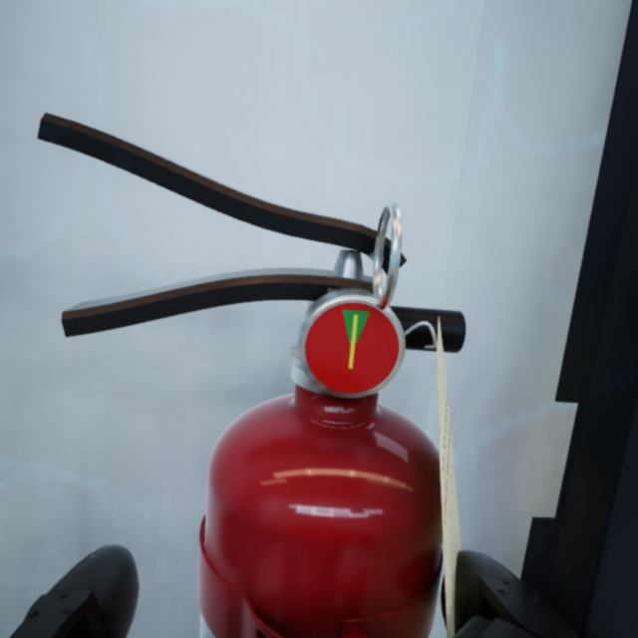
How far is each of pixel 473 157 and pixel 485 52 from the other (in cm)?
4.3

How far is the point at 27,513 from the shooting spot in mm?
271

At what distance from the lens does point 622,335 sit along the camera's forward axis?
0.400ft

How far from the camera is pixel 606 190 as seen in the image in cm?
12.2

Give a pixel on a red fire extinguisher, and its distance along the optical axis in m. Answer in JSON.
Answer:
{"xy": [360, 501], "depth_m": 0.137}

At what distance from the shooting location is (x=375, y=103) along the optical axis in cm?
24.0

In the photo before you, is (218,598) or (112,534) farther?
(112,534)

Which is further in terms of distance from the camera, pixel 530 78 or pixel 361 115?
pixel 361 115

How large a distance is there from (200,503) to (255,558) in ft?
0.479

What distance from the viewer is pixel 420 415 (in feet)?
0.904

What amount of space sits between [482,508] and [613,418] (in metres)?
0.093

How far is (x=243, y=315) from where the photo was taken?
257 millimetres

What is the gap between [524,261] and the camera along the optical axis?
181 millimetres

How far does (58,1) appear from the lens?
221 mm

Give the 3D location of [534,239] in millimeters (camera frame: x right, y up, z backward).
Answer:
(71, 26, -176)

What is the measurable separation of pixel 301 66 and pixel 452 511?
190 mm

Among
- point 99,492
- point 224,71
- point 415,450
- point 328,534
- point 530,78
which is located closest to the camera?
point 328,534

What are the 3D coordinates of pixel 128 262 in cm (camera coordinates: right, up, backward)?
(-8.8, 2.6, -24.7)
